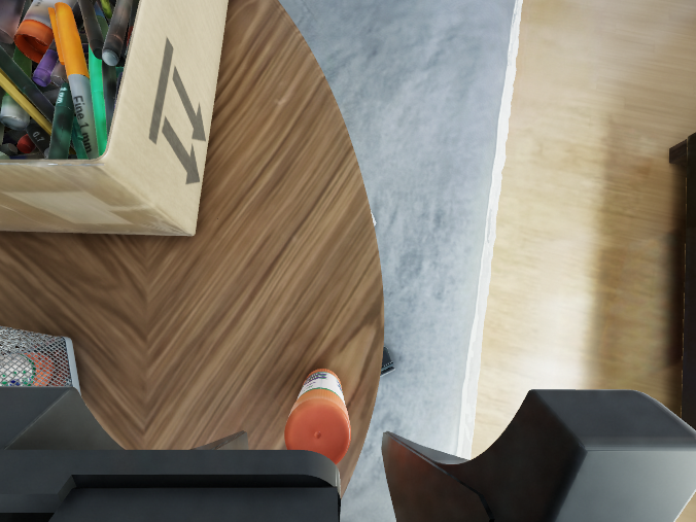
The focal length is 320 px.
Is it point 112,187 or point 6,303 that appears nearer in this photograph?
point 112,187

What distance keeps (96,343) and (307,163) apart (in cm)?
20.9

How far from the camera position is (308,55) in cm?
28.5

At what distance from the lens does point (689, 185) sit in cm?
126.0

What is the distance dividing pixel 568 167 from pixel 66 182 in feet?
5.320

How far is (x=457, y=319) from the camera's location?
737 mm

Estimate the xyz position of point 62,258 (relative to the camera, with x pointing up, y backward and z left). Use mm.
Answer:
(1, -235, 218)

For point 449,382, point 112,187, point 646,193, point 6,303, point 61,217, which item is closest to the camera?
point 112,187

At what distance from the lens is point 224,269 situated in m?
0.241

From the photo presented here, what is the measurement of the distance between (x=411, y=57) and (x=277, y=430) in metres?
0.953

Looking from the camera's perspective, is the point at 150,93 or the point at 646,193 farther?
the point at 646,193

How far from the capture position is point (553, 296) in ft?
4.048

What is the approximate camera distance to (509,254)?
1.263 metres

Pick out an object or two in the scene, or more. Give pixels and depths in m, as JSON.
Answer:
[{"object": "orange marker", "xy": [79, 77], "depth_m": 0.208}]

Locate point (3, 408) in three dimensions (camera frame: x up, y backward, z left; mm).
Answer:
(-20, -41, 47)

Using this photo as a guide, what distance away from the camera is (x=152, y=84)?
173mm

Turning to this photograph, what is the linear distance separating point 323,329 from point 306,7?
3.256 feet

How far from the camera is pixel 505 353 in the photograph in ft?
3.866
